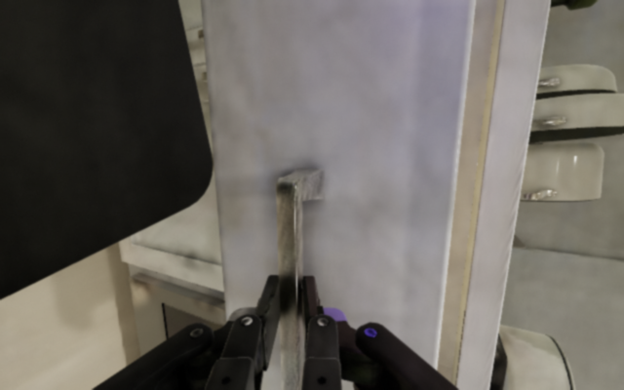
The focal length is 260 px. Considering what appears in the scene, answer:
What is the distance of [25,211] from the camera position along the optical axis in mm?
73

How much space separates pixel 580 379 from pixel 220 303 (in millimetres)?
1147

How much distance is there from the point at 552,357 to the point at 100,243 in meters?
0.714

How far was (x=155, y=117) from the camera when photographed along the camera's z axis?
10.5 cm

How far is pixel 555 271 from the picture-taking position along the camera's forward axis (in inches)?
31.41

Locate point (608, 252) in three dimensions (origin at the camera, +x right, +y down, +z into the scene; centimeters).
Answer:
(87.1, 16.7, 75.2)

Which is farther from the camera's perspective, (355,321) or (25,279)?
(355,321)

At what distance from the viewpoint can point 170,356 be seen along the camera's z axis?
0.090 metres

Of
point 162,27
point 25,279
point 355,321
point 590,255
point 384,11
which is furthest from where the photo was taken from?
point 590,255

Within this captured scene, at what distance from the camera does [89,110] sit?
0.278 ft

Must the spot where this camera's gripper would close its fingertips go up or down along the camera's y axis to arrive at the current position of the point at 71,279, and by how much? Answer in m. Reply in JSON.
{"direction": "down", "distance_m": 0.169}

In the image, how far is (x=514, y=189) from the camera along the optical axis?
28.0 centimetres

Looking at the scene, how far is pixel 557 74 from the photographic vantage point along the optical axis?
0.531m

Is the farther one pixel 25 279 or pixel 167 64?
pixel 167 64

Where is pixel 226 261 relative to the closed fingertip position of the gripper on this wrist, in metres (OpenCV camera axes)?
(-0.055, -0.005, 0.048)

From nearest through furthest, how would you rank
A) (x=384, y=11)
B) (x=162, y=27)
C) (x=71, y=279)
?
(x=162, y=27) → (x=384, y=11) → (x=71, y=279)

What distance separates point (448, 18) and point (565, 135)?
86.2cm

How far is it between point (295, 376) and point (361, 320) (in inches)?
1.96

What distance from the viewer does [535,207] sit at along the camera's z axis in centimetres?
80.5

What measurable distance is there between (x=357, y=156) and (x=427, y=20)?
69mm

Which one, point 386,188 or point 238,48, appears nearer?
point 386,188

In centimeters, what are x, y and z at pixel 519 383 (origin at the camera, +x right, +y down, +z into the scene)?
(37.8, 34.4, 46.8)

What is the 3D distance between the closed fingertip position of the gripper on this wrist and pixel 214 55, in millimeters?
160

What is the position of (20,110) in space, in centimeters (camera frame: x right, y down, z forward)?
(-8.0, -2.3, 7.1)

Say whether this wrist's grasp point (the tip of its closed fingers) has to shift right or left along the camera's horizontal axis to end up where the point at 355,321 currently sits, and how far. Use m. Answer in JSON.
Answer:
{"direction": "right", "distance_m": 0.039}

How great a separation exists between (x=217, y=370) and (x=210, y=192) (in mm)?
470

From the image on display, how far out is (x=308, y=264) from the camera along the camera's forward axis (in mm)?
169
